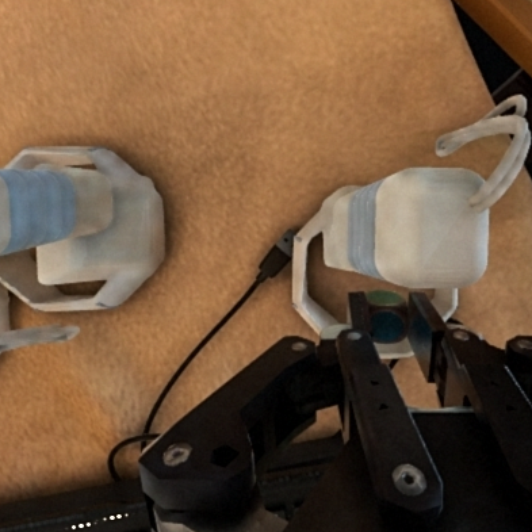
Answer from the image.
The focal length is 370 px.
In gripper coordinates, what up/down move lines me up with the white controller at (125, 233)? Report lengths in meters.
Up by 0.028 meters
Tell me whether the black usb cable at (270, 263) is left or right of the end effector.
Left
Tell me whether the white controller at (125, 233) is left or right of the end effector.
Left
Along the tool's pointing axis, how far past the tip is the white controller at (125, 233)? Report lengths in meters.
0.032 meters
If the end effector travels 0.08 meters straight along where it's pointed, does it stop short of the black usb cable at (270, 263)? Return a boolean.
False
